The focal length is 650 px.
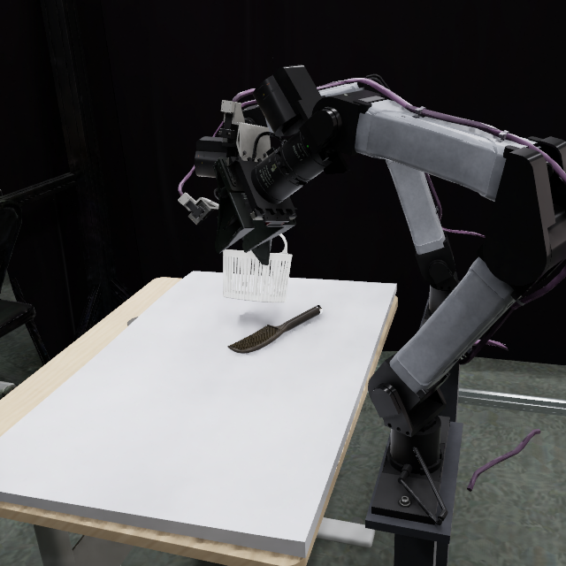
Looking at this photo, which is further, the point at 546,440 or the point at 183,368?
the point at 546,440

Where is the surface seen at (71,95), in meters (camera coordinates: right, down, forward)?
(-0.698, -0.616, 2.147)

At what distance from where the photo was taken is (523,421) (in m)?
1.995

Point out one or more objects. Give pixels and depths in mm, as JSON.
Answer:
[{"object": "white plastic basket", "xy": [280, 276], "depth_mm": 1239}, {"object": "dark comb", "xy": [265, 333], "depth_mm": 1225}]

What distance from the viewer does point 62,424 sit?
0.997 m

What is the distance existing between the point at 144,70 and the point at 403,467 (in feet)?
6.200

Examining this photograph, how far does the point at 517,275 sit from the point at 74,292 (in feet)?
7.311

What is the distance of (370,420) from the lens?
204.5cm

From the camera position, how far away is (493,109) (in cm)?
193.3

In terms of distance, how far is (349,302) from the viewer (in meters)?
1.356

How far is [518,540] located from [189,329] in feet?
3.124

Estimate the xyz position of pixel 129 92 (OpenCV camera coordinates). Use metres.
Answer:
(-0.548, -0.681, 2.330)

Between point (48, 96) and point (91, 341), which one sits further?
point (48, 96)

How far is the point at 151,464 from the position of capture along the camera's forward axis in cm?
89.1

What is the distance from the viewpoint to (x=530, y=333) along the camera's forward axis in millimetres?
2143

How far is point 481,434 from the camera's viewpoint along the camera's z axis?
1946 mm

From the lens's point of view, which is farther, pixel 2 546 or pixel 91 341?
pixel 2 546

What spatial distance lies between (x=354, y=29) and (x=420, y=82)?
0.855 feet
